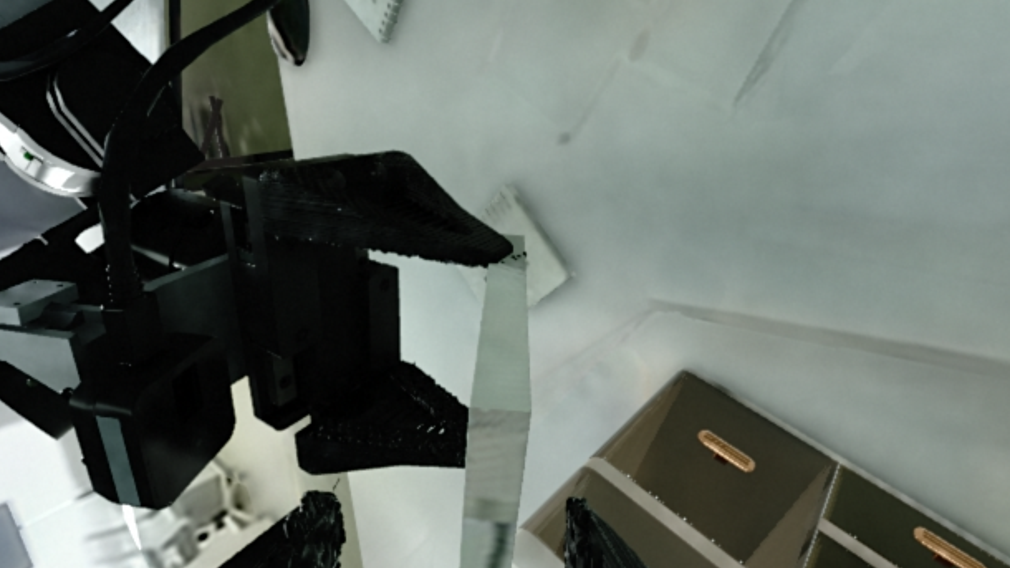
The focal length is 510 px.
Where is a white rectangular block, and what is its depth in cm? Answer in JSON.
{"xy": [479, 558], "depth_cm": 11.0}
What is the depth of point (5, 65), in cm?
18.3
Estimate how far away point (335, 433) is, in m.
0.20
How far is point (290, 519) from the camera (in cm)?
7.4
